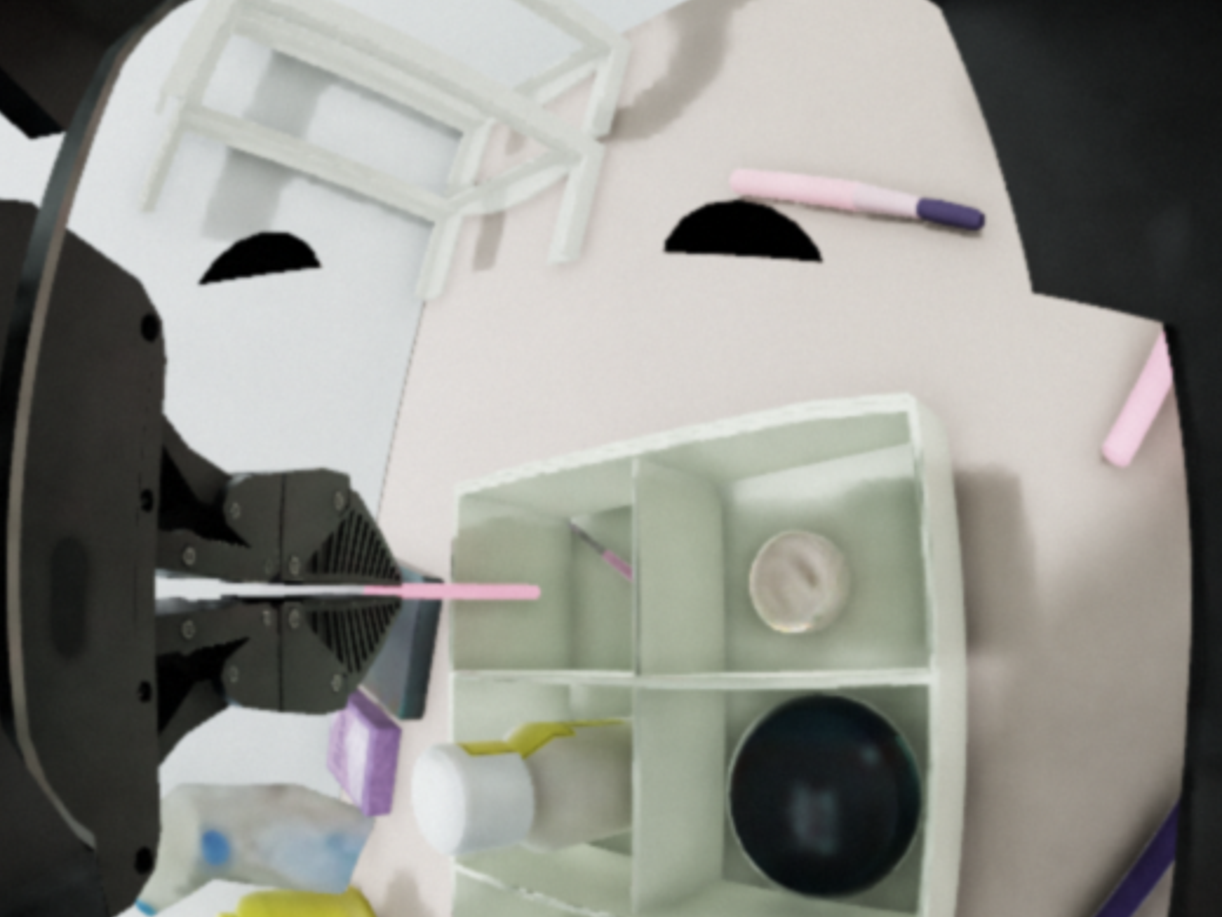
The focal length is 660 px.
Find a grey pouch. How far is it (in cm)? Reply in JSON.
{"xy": [264, 824], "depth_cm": 37.3}
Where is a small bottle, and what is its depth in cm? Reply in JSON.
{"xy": [581, 795], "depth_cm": 19.5}
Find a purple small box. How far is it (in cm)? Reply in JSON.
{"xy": [365, 727], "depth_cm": 38.8}
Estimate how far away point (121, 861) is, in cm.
5.8
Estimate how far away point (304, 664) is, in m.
0.140
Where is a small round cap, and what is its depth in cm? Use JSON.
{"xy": [814, 577], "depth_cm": 19.1}
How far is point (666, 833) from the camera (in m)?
0.192
